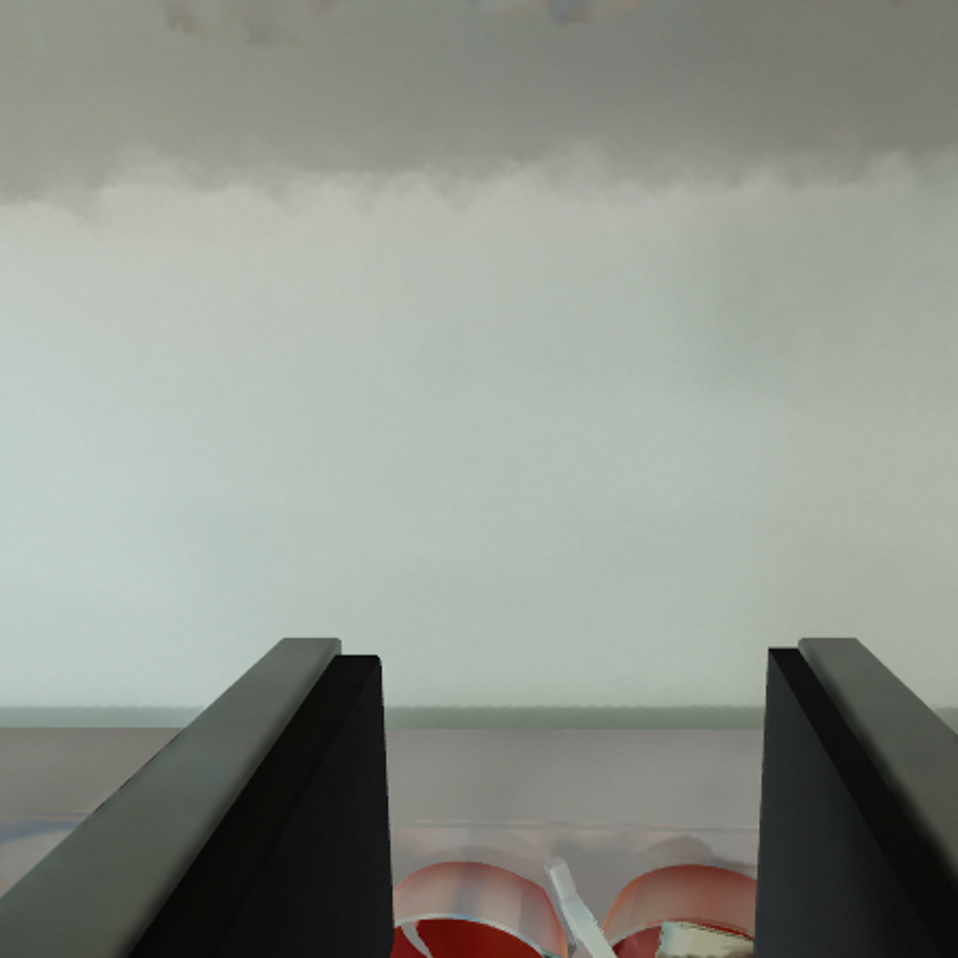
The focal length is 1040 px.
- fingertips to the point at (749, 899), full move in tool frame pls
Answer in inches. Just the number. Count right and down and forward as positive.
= [0.9, 1.7, 2.3]
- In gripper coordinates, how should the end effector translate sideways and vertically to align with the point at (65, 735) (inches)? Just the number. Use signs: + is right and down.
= [-3.4, 1.4]
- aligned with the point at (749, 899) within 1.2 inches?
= No.
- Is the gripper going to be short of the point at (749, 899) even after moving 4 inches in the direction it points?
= No.
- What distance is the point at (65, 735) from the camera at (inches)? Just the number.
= 6.9
